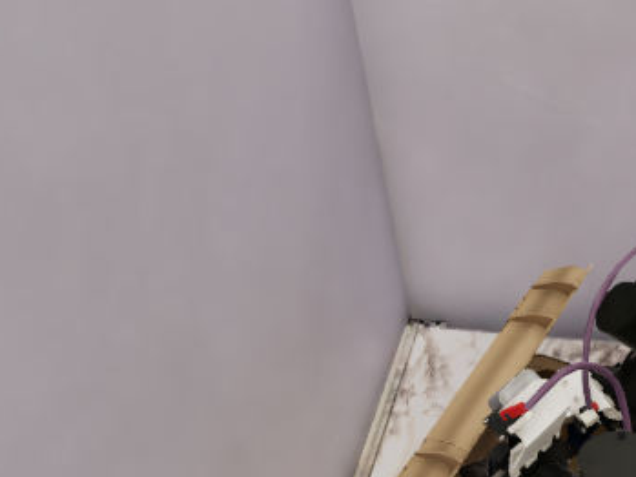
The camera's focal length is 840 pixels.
(1) How far off is the spot at pixel (401, 193) from whoever took this picture?
Solution: 135 centimeters
(2) How far off is the spot at pixel (256, 188) from whoever took this picture?
Solution: 92 centimeters
(3) How far off is the spot at pixel (518, 417) from whoever took this picture?
Solution: 64 centimeters
